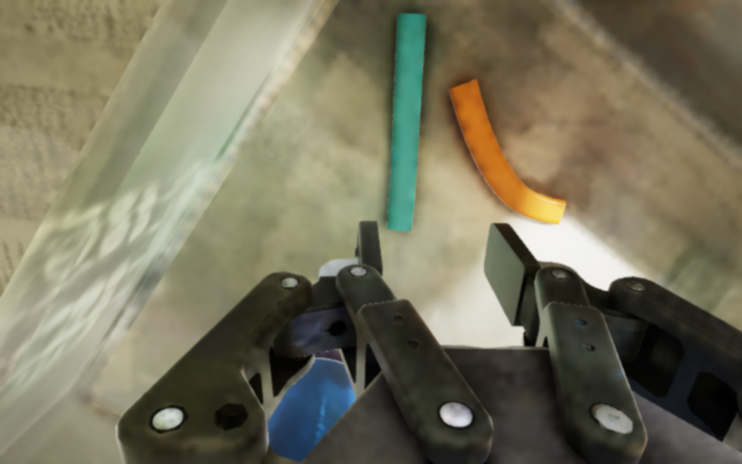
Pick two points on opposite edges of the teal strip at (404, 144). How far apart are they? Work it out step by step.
Actual size ≈ 12.2 cm
Endpoints: (399, 230), (412, 13)
Size in pixels = sqrt((412 - 399)^2 + (230 - 13)^2) = 217 px
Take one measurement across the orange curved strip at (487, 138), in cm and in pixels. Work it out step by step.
Actual size ≈ 10.2 cm
Endpoints: (450, 88), (549, 223)
Size in pixels = sqrt((549 - 450)^2 + (223 - 88)^2) = 167 px
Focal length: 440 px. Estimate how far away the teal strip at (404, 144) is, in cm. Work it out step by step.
Distance from the camera = focal length * actual size / size in pixels = 440 * 12.2 / 217 = 24.7 cm
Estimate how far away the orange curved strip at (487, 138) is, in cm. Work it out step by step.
Distance from the camera = focal length * actual size / size in pixels = 440 * 10.2 / 167 = 26.9 cm
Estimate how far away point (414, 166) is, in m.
0.263
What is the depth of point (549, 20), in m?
0.248
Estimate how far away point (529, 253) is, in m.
0.140
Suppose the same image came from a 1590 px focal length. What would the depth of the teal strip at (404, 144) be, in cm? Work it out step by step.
Distance from the camera = focal length * actual size / size in pixels = 1590 * 12.2 / 217 = 89.4 cm
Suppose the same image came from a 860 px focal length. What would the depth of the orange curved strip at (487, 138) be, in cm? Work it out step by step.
Distance from the camera = focal length * actual size / size in pixels = 860 * 10.2 / 167 = 52.5 cm
